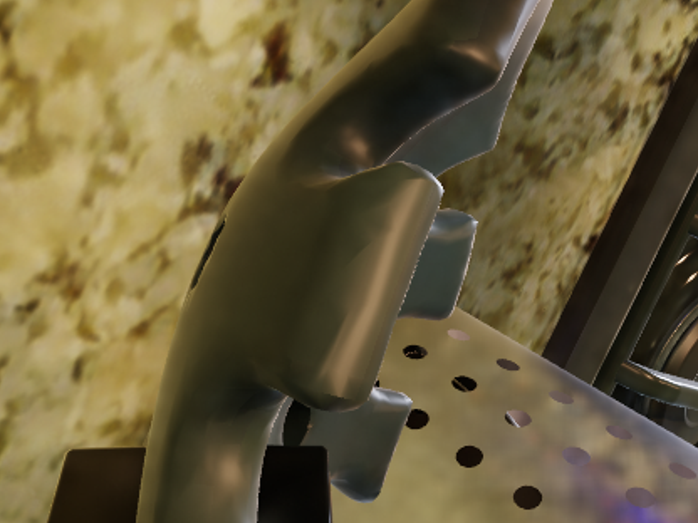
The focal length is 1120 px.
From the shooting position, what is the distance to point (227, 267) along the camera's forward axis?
80 mm

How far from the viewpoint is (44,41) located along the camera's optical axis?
211 millimetres

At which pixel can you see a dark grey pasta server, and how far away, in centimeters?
(299, 245), 7.2 centimeters

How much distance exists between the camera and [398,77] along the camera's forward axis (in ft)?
0.26

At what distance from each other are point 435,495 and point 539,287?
16.0 centimetres

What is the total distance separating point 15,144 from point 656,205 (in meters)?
0.25

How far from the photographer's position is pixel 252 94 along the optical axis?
255 millimetres

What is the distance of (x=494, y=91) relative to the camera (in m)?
0.12

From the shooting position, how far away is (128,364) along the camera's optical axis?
0.866 feet

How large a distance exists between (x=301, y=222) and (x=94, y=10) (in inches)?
6.20

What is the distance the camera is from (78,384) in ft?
0.84

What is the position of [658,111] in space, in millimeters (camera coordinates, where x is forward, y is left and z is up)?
(391, -106, 52)

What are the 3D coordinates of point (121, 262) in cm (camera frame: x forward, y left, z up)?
(24.9, 5.1, 0.0)

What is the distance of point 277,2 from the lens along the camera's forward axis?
0.25m
